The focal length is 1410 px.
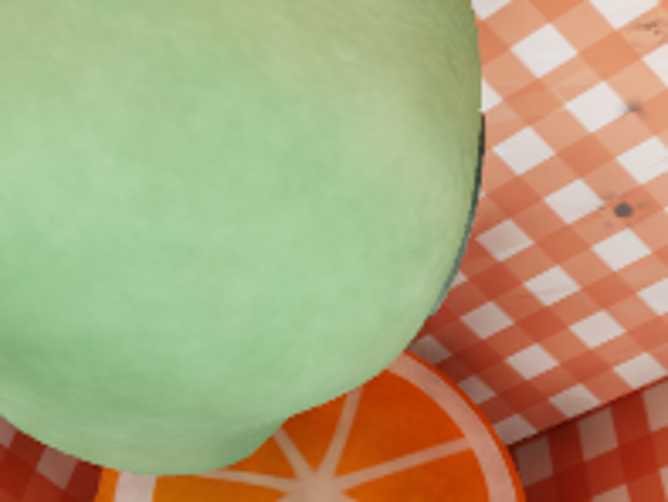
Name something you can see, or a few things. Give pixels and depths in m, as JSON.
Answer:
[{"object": "green plush toy", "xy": [93, 201], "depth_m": 0.113}]

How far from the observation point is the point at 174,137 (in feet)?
0.37

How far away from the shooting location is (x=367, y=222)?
0.384ft

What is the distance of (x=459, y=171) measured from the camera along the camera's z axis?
0.12m

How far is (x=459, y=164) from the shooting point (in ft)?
0.40

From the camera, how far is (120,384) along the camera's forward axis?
0.12m

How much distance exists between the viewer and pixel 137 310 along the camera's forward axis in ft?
0.38

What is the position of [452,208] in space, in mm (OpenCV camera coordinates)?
(10, -4, 122)

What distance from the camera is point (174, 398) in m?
0.12

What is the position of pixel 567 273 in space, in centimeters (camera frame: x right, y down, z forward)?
(3.0, 0.3, 19.1)

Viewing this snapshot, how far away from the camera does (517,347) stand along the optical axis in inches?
7.91
